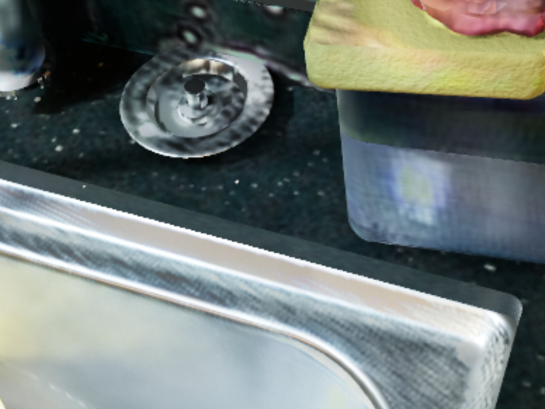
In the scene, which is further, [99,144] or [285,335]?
[99,144]

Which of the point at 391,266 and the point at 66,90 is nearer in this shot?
the point at 391,266

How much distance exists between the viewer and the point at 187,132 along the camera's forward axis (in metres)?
0.47

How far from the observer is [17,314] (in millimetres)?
536

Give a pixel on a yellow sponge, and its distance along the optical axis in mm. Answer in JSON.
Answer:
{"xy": [406, 54], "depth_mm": 313}

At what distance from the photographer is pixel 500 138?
0.35 m

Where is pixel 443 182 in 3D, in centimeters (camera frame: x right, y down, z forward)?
(6.8, -0.9, 37.8)

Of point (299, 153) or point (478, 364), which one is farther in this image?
point (299, 153)

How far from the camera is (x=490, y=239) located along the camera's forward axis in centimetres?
40.2

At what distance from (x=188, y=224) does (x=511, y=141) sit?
0.572 ft

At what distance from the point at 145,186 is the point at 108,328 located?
91mm

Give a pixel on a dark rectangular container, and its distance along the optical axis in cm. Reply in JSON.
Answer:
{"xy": [412, 194], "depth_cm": 38.9}

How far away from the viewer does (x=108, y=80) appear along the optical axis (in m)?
0.51

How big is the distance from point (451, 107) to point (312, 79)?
0.173 feet

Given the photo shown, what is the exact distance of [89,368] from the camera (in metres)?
0.55

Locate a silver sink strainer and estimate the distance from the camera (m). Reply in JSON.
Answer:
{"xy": [201, 113], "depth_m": 0.477}

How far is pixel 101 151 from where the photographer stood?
18.86 inches

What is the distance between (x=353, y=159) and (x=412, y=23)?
0.254 ft

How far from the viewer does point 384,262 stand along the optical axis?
423mm

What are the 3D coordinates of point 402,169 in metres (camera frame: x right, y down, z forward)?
(0.052, -0.014, 0.377)
